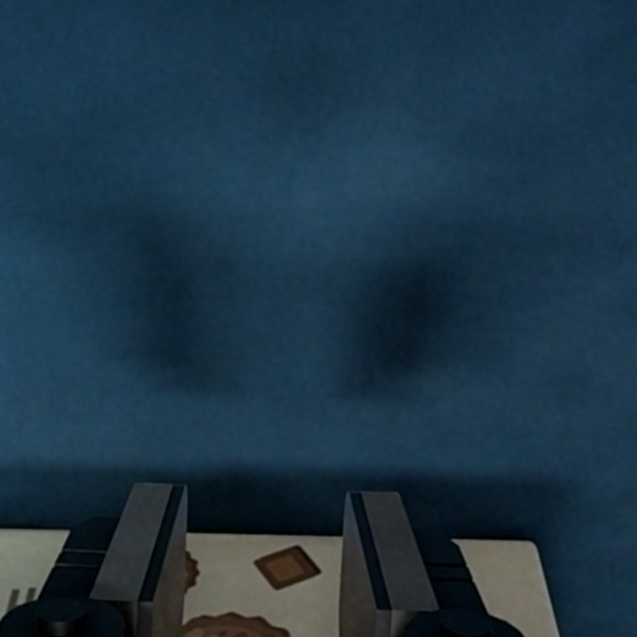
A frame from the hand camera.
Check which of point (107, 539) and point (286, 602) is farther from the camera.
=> Point (286, 602)
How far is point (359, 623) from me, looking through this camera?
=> Around 13.6 centimetres
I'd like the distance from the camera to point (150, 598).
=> Around 12.1 centimetres
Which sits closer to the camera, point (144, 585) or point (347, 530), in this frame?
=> Point (144, 585)
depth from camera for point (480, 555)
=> Around 19.8 centimetres
